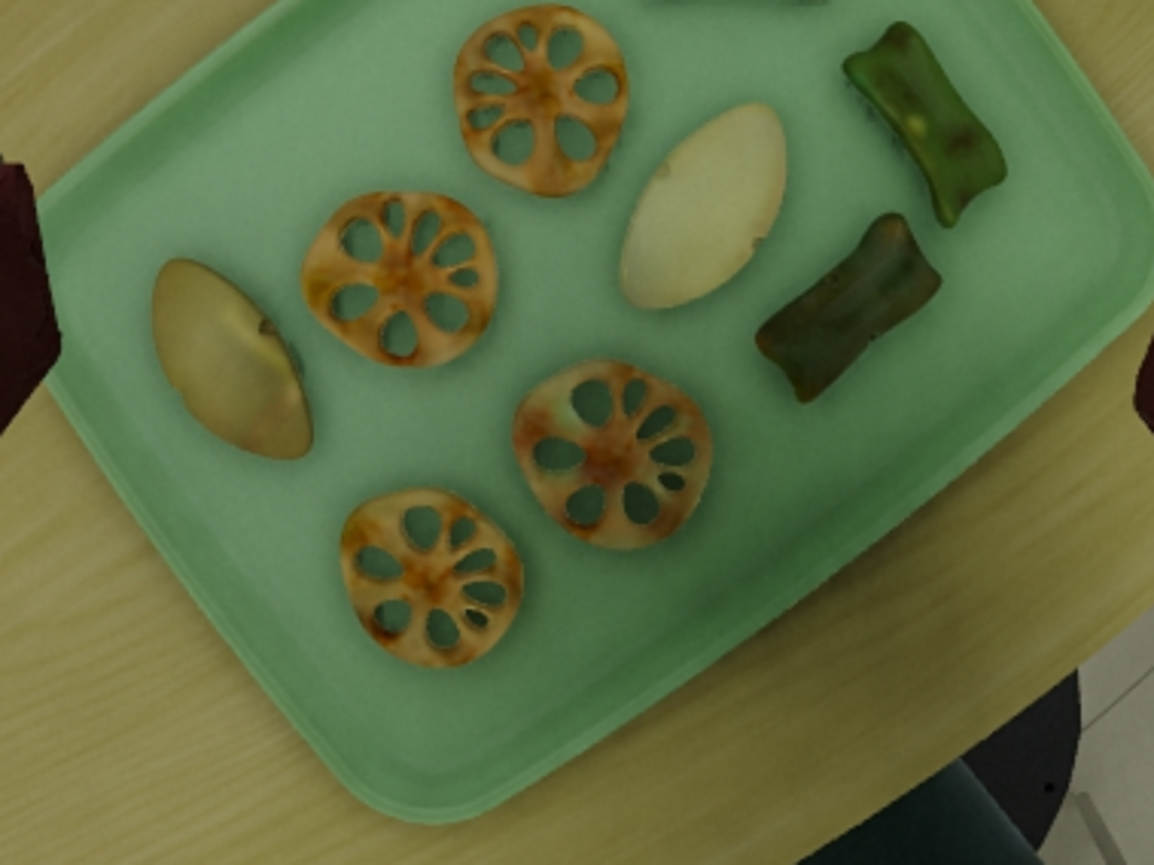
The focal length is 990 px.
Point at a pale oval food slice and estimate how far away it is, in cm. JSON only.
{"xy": [729, 159], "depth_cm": 26.1}
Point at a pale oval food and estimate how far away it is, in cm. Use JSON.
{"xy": [214, 351], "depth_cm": 26.2}
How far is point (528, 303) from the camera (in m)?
0.273
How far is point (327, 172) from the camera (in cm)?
27.4
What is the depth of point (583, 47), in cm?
26.6
